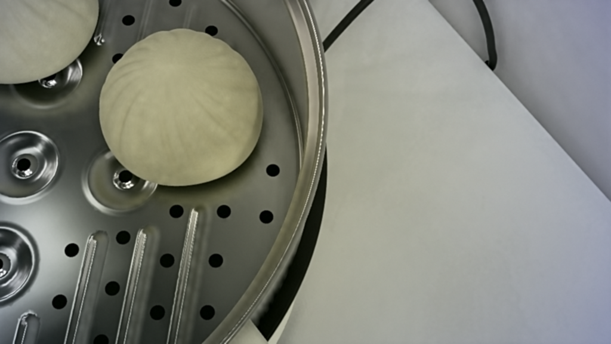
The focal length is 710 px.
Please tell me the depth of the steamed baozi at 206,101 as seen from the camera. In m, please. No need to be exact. about 0.32 meters
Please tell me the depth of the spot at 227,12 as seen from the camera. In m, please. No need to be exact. about 0.39 meters
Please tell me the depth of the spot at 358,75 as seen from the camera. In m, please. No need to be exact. about 0.54 meters
